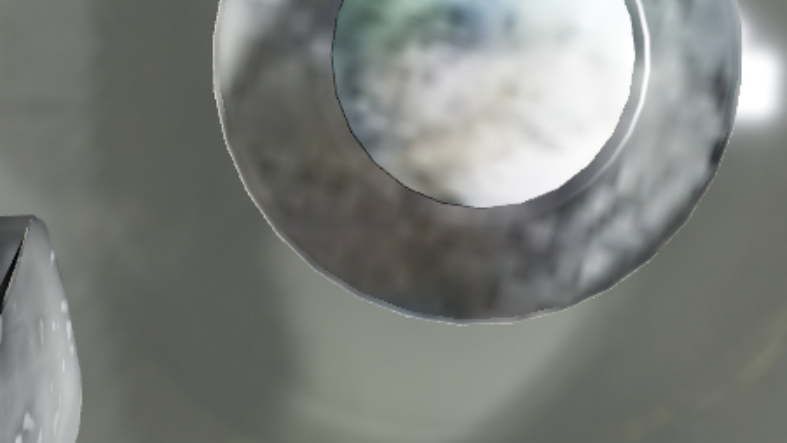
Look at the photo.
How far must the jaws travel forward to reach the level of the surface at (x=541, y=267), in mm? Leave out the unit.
11
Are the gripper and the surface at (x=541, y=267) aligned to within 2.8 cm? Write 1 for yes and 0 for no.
1
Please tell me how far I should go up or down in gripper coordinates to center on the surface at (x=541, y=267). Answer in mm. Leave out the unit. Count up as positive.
-12
